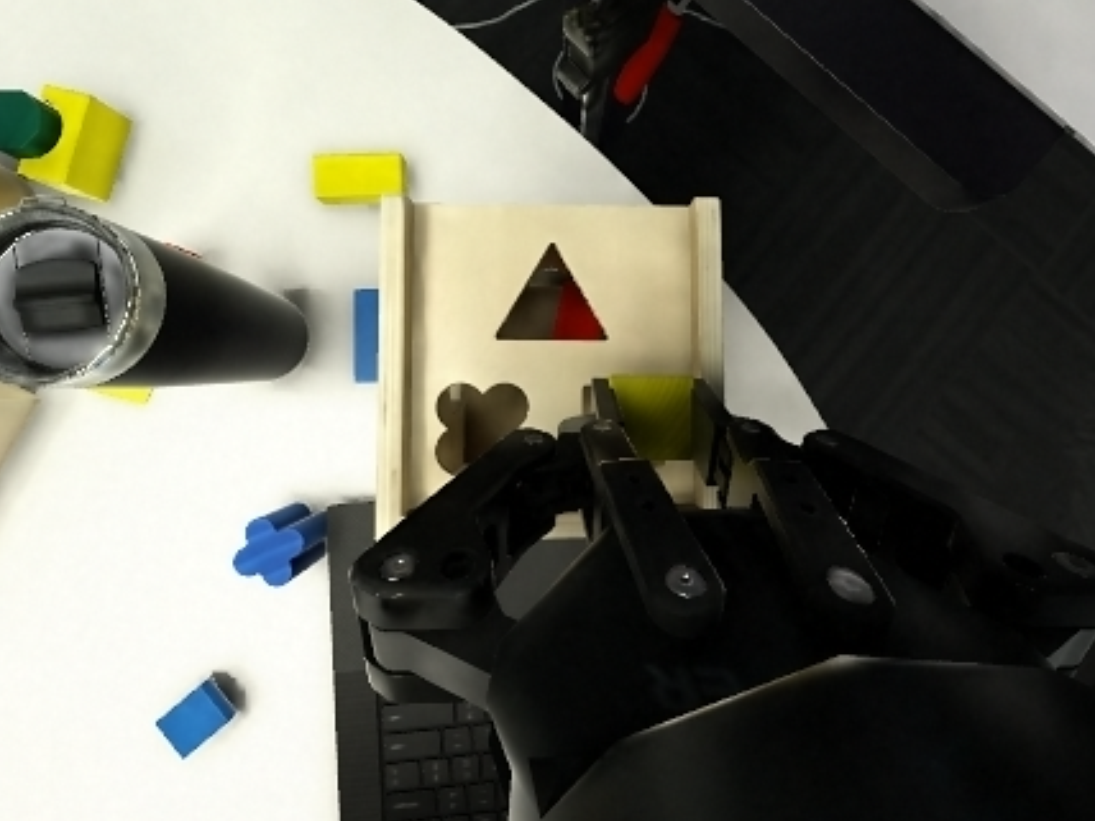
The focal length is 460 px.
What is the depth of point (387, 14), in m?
0.337
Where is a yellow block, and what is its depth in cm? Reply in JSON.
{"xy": [78, 167], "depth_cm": 29.7}
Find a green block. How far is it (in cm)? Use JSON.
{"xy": [31, 121], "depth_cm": 28.1}
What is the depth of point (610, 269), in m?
0.200
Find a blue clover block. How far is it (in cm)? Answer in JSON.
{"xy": [277, 553], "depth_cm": 27.3}
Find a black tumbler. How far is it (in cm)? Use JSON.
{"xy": [231, 313], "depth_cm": 23.2}
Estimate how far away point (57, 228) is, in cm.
18.4
